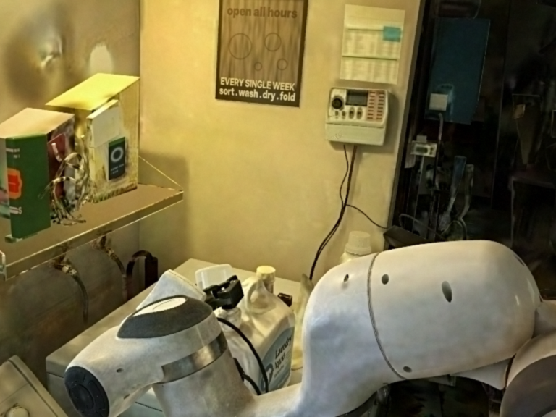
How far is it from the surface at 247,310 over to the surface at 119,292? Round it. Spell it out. one hundred one centimetres
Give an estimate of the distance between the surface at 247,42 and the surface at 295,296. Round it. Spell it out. eighty centimetres
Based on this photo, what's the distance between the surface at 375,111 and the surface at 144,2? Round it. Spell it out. eighty-five centimetres
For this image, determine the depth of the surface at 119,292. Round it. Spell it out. one hundred eighty-seven centimetres
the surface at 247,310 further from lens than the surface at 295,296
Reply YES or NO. NO
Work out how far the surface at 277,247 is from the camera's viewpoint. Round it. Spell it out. one hundred seventy-seven centimetres
